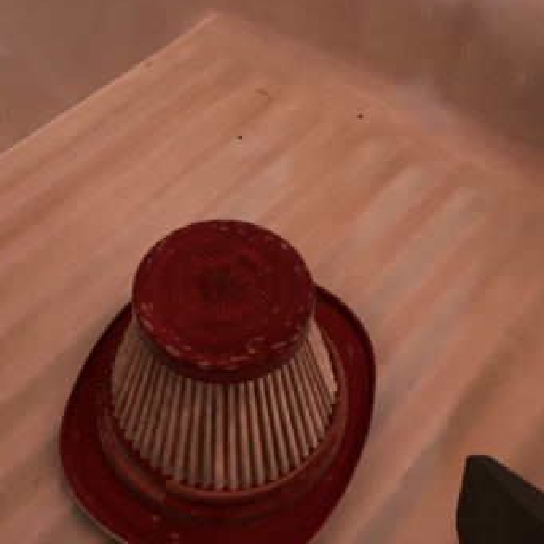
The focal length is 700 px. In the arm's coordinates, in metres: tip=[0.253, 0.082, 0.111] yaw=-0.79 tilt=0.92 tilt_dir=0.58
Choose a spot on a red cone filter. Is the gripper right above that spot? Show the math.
Red cone filter: pixel (212, 340)
Spot straight below the gripper: (119, 535)
Gap right in the image ≈ 0.013 m
Gap up in the image ≈ 0.040 m
Image right, in the arm's axes = (cos(yaw), sin(yaw)) = (cos(-0.79), sin(-0.79)) = (0.704, -0.710)
Image up, in the arm's axes = (-sin(yaw), cos(yaw)) = (0.710, 0.704)
Move = gap right · image right + gap up · image up = 0.013 · (0.704, -0.710) + 0.040 · (0.710, 0.704) = (0.038, 0.019) m
Goal = tip + move = (0.253, 0.082) + (0.038, 0.019) = (0.291, 0.101) m
Distance to move = √(0.038² + 0.019²) = 0.042 m
Lined up (within 0.02 m)? 0.042 ≥ 0.02, so no
